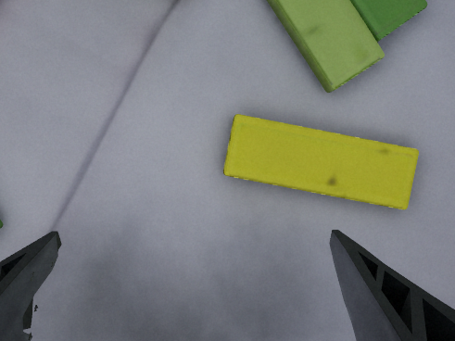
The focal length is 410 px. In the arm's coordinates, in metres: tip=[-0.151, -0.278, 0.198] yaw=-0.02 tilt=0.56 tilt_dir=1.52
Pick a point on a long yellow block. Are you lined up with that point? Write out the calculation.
Long yellow block: pixel (386, 173)
Where the gripper would land: (206, 193)
Offset right in the image ≈ 0.087 m
Offset up in the image ≈ 0.010 m
Image right, in the arm's axes = (cos(yaw), sin(yaw)) = (cos(-0.02), sin(-0.02)) = (1.000, -0.020)
Image up, in the arm's axes = (-sin(yaw), cos(yaw)) = (0.020, 1.000)
Move = offset right × image right + offset up × image up = 0.087 × (1.000, -0.020) + 0.010 × (0.020, 1.000) = (0.087, 0.008) m
New position = tip + move = (-0.151, -0.278) + (0.087, 0.008) = (-0.064, -0.270) m
Distance to move = √(0.087² + 0.008²) = 0.087 m
Lined up (within 0.02 m)? 0.087 ≥ 0.02, so no
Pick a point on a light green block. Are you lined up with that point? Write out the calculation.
Light green block: pixel (330, 52)
Where the gripper would land: (206, 193)
Offset right in the image ≈ 0.060 m
Offset up in the image ≈ 0.068 m
Image right, in the arm's axes = (cos(yaw), sin(yaw)) = (cos(-0.02), sin(-0.02)) = (1.000, -0.020)
Image up, in the arm's axes = (-sin(yaw), cos(yaw)) = (0.020, 1.000)
Move = offset right × image right + offset up × image up = 0.060 × (1.000, -0.020) + 0.068 × (0.020, 1.000) = (0.061, 0.067) m
New position = tip + move = (-0.151, -0.278) + (0.061, 0.067) = (-0.090, -0.211) m
Distance to move = √(0.061² + 0.067²) = 0.091 m
Lined up (within 0.02 m)? 0.091 ≥ 0.02, so no
